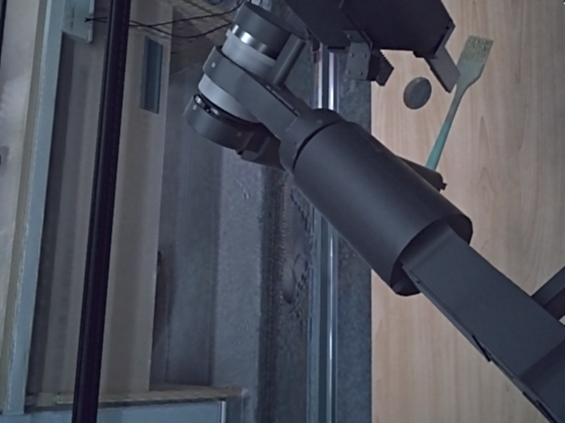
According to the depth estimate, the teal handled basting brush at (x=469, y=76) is 0.71 m from the camera.
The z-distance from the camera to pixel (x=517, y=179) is 0.86 m.
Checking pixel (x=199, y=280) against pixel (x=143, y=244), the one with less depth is pixel (x=143, y=244).
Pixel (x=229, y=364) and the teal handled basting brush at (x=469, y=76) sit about 1.54 m from each other.
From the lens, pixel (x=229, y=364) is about 2.08 m away.
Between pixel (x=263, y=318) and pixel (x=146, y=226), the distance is 0.44 m.
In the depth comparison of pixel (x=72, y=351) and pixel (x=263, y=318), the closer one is pixel (x=72, y=351).
